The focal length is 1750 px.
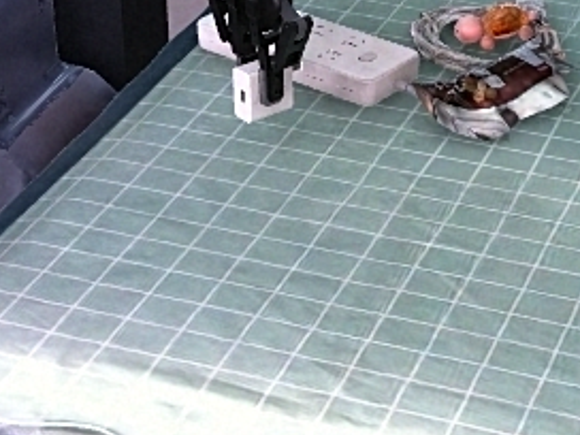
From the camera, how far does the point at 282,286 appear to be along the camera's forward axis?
1449 millimetres

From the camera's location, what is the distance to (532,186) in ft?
5.213

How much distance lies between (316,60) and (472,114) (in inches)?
6.97

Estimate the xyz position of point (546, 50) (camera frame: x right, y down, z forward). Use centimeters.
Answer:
(26.5, -17.3, 180.2)

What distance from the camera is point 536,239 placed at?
4.949 feet

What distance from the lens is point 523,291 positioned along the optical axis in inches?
56.64

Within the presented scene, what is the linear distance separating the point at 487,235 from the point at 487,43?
36.9 centimetres

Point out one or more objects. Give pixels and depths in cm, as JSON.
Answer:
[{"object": "white charger", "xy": [246, 109], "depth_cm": 162.6}, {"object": "white power strip", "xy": [325, 65], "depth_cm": 173.7}, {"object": "brown snack bag", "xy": [517, 90], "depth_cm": 170.7}]

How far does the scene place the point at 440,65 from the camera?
179.6 centimetres

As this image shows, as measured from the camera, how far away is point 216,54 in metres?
1.830

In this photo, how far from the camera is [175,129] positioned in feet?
5.542

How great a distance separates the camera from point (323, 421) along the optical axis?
1.290 metres

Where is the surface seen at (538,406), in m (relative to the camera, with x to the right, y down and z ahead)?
(0.187, 0.142, 1.302)

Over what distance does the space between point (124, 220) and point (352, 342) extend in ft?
0.889

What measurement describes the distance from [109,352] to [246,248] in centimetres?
18.4
